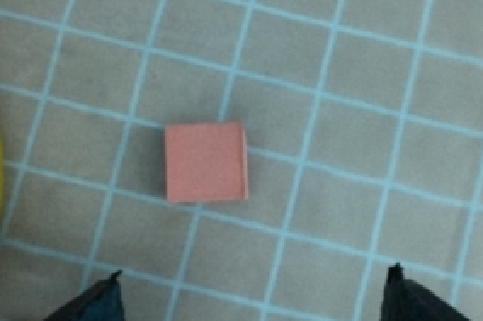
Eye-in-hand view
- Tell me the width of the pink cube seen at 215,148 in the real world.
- About 1.4 in across.
